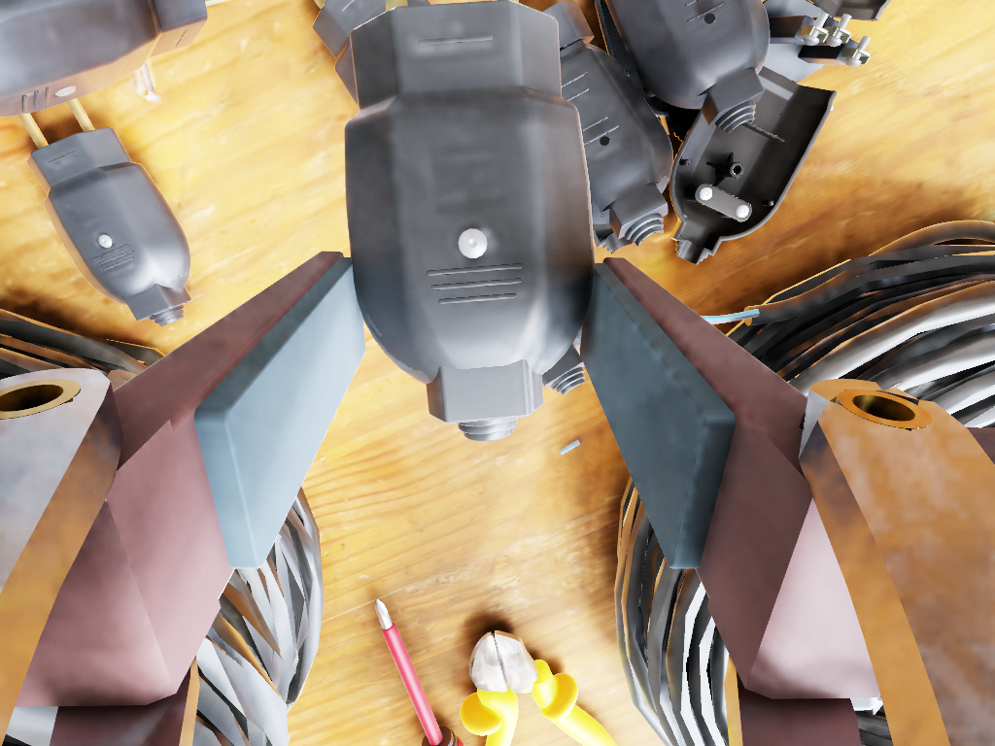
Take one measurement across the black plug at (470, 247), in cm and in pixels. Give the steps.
Actual size ≈ 7.3 cm
Endpoints: (453, 3), (485, 440)
Apparent size = √((485 - 453)² + (440 - 3)²) = 438 px
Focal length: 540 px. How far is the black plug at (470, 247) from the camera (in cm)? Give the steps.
Depth = focal length · actual size / apparent size = 540 · 7.3 / 438 = 9.0 cm
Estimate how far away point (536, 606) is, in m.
0.29
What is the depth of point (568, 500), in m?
0.27
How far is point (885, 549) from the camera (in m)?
0.03
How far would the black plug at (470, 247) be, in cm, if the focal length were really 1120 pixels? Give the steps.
Depth = focal length · actual size / apparent size = 1120 · 7.3 / 438 = 18.7 cm
